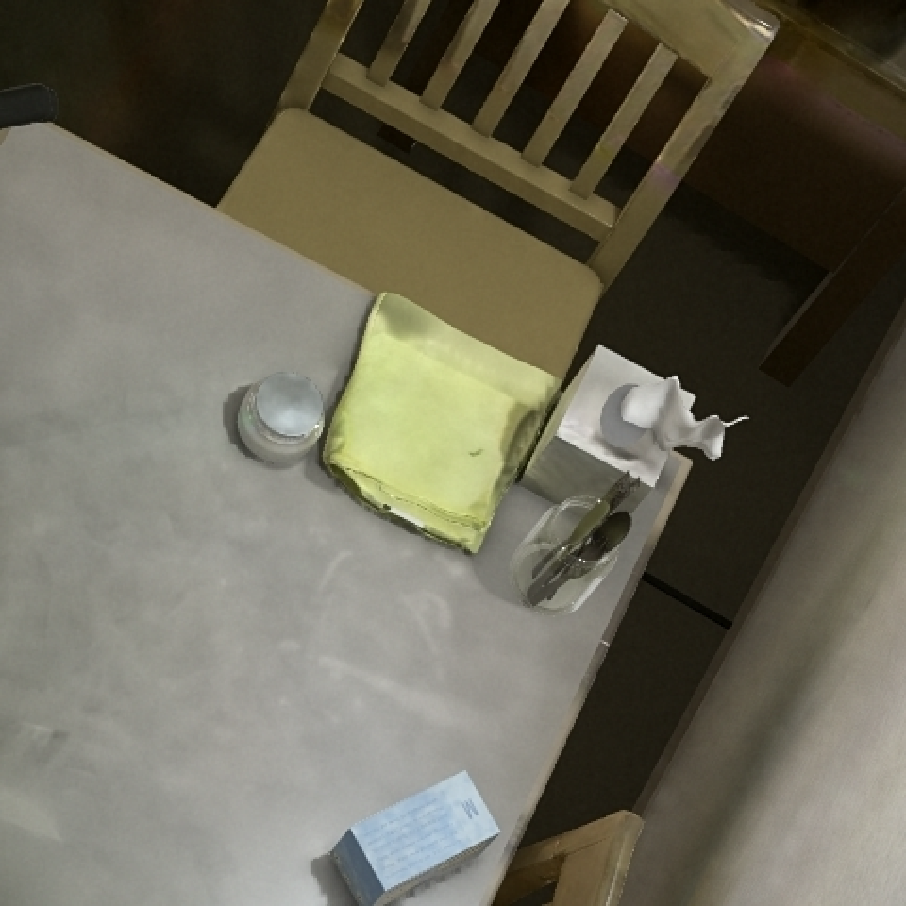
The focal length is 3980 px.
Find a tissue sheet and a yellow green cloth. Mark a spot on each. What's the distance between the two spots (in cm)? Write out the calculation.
Tissue sheet: at (669, 402), depth ≈ 378.0 cm
Yellow green cloth: at (444, 470), depth ≈ 384.5 cm
Gap across the image ≈ 22.5 cm
Depth gap = 384.5 − 378.0 = 6.5 cm
Total distance = √(gap across the image² + depth gap²) = √(22.5² + 6.5²) = 23.4 cm
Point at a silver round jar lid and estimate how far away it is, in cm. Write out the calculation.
Position in the image: (276, 402)
Edge pixels: (252, 406), (322, 406)
Span in the image = 322 − 252 = 70 px
Real span ≈ 6.7 cm
Distance = focal length × real span ÷ span in the image = 3980 × 6.7 ÷ 70 = 380.9 cm
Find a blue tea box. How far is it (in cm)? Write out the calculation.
Position in the image: (363, 855)
Edge pixels: (343, 877), (486, 806)
Span in the image = √((486 − 343)² + (877 − 806)²) = 160 px
Real span ≈ 14.8 cm
Distance = focal length × real span ÷ span in the image = 3980 × 14.8 ÷ 160 = 368.1 cm
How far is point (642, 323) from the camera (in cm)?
487.5
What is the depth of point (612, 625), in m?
3.865
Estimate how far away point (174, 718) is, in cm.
369.7
